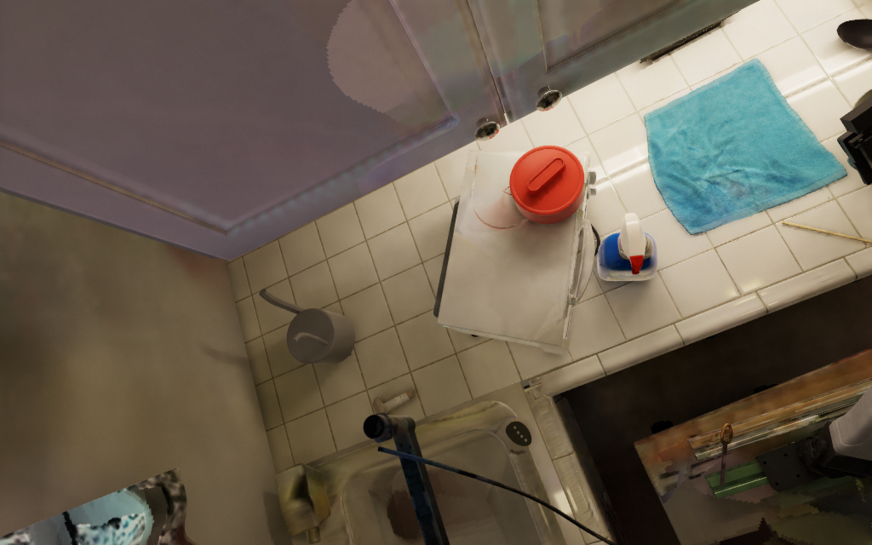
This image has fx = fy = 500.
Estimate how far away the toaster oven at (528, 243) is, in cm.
87.8
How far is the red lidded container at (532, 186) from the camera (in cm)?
82.4
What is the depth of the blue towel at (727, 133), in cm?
103.6
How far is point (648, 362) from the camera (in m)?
1.814
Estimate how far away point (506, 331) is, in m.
0.859
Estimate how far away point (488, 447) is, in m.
1.209
